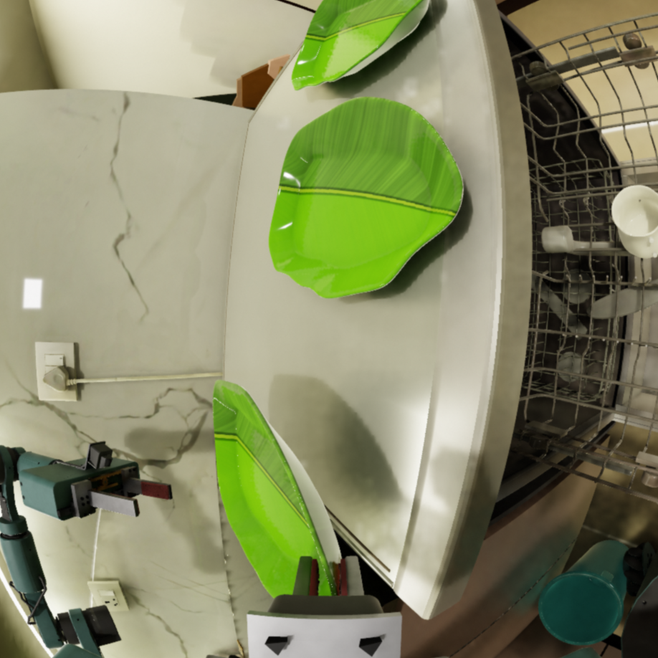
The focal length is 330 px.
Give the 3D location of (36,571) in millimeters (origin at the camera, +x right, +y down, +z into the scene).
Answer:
(-430, 349, 256)

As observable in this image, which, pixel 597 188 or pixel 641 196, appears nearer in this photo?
pixel 641 196

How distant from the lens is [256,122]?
1.799 ft

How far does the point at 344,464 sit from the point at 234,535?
485 millimetres

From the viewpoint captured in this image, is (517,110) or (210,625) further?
(210,625)

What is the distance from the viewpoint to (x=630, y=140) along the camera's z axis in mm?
544

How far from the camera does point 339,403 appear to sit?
0.813ft

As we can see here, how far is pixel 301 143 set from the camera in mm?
288

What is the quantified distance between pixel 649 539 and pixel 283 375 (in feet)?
3.337

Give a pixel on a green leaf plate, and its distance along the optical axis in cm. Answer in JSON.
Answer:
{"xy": [366, 160], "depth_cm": 21.6}

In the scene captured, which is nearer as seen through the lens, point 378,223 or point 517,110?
point 517,110

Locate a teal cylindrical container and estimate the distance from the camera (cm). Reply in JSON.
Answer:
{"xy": [591, 589], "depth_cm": 52.5}

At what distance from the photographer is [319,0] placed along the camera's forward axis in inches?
33.64

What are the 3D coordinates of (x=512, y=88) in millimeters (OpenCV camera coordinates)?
(104, -139, 136)

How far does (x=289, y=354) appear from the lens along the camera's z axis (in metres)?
0.337

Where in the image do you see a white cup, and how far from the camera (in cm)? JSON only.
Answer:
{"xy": [645, 223], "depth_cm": 25.8}

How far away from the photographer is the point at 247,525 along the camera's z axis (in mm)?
254

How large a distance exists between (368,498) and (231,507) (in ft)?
0.511

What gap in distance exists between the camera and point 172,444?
2.064ft

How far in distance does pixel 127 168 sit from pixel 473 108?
0.665 meters
